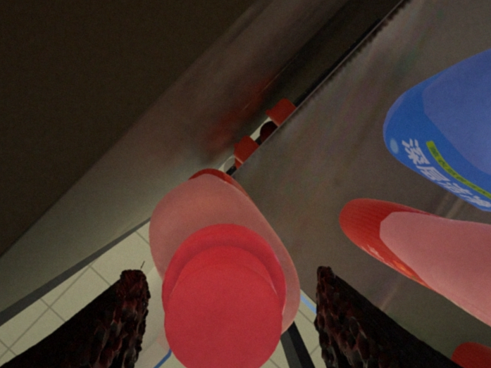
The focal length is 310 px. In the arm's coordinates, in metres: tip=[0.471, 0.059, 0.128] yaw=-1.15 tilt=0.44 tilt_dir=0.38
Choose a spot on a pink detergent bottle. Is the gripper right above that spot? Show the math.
Pink detergent bottle: pixel (401, 237)
Spot straight below the gripper: (227, 209)
Offset right in the picture ≈ 0.103 m
Offset up in the picture ≈ -0.005 m
Picture right, in the arm's axes = (cos(yaw), sin(yaw)) = (cos(-1.15), sin(-1.15)) = (0.408, -0.913)
Picture up, in the arm's axes = (-sin(yaw), cos(yaw)) = (0.913, 0.408)
Move = offset right · picture right + offset up · picture up = 0.103 · (0.408, -0.913) + (-0.005) · (0.913, 0.408) = (0.037, -0.096) m
New position = tip + move = (0.471, 0.059) + (0.037, -0.096) = (0.508, -0.037) m
Distance to move = √(0.037² + (-0.096)²) = 0.103 m
Lined up (within 0.02 m)? 0.103 ≥ 0.02, so no
